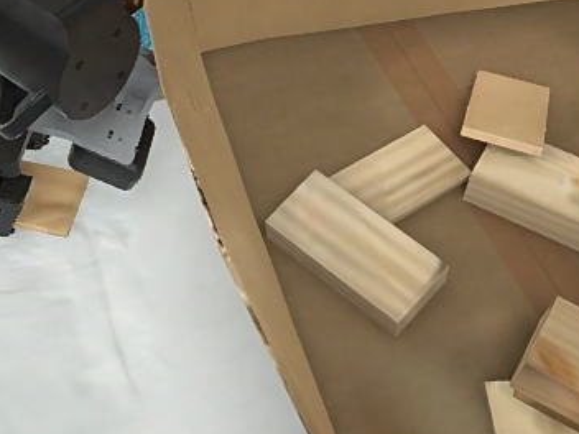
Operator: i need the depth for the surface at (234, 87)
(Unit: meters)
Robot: Approximately 0.720 m.
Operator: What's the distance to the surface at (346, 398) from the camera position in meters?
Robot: 0.598 m or so.
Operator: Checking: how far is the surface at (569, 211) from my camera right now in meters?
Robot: That's 0.648 m.
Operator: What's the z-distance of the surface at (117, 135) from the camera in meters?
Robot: Somewhere near 0.593 m.
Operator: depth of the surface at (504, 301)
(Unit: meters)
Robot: About 0.641 m.
